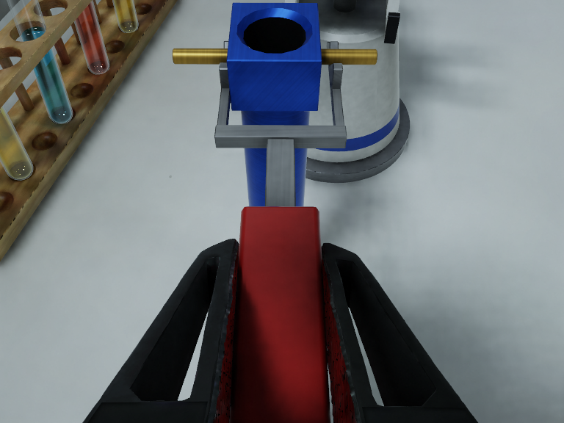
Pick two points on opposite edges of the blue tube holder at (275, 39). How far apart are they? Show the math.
Real size ≈ 4.2 cm
Edges: (231, 105), (317, 8)
Size in pixels = sqrt((317 - 231)^2 + (105 - 8)^2) = 130 px
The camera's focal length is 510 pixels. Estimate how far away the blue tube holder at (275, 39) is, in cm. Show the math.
Depth = focal length * real size / size in pixels = 510 * 4.2 / 130 = 16.5 cm
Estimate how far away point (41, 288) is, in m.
0.31
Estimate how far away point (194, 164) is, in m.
0.37
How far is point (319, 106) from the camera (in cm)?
32.9
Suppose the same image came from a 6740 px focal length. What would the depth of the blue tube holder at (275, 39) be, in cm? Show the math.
Depth = focal length * real size / size in pixels = 6740 * 4.2 / 130 = 217.8 cm
